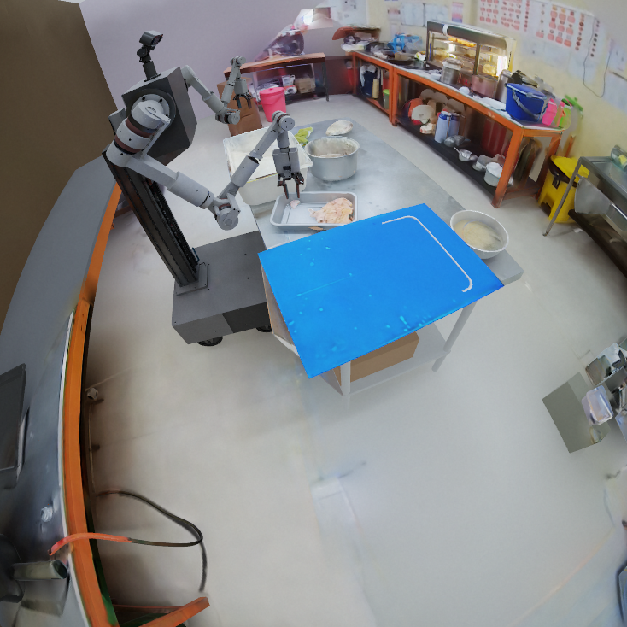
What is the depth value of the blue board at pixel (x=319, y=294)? around 780 mm
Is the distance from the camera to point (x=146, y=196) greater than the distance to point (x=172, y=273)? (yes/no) no
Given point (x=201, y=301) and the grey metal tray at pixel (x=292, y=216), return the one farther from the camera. point (x=201, y=301)
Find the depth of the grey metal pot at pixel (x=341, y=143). around 1286 mm
